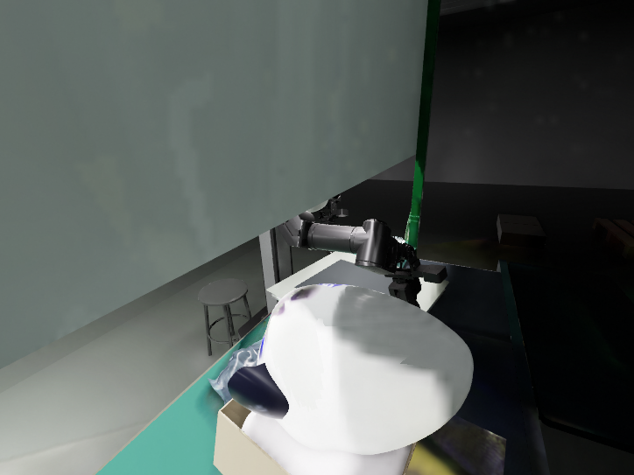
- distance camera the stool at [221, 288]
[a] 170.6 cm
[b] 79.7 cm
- a
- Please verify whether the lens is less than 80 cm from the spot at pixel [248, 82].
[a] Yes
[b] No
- a
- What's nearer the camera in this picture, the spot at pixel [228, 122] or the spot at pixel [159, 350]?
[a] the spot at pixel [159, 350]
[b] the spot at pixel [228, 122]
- b
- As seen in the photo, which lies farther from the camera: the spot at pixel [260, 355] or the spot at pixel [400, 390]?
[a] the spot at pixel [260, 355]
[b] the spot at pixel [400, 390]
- a
